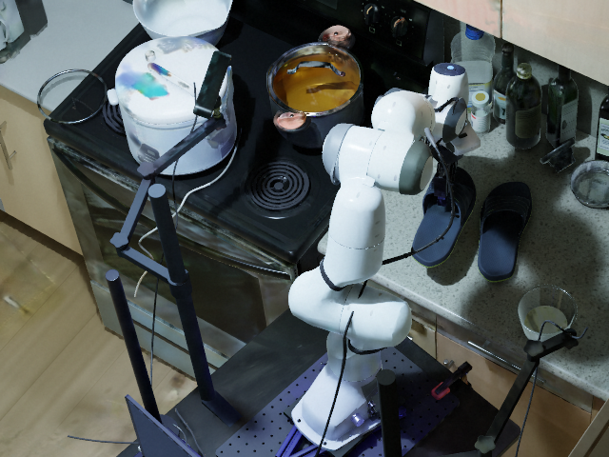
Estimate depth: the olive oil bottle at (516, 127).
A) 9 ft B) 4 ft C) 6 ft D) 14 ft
D) 14 ft
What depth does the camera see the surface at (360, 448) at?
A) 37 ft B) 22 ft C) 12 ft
C) 12 ft
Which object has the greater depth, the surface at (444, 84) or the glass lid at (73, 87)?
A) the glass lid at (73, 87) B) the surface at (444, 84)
A) the glass lid at (73, 87)
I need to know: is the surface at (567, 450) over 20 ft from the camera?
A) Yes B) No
B) No
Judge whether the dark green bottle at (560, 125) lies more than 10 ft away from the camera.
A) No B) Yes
B) Yes
